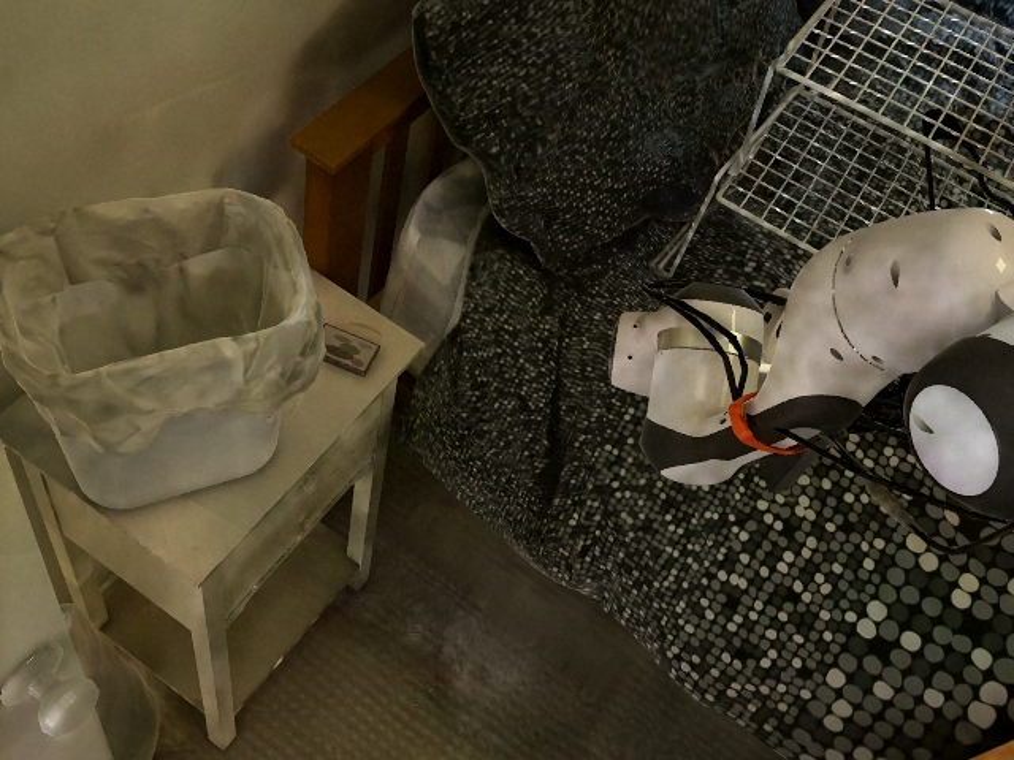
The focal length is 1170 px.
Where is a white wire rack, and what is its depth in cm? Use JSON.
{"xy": [792, 239], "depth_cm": 132.0}
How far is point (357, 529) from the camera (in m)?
1.781
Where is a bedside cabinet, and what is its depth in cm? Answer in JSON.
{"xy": [202, 572], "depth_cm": 121.2}
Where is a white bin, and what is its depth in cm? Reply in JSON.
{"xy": [195, 290], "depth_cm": 120.1}
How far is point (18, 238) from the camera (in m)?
1.067
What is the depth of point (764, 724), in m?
1.406
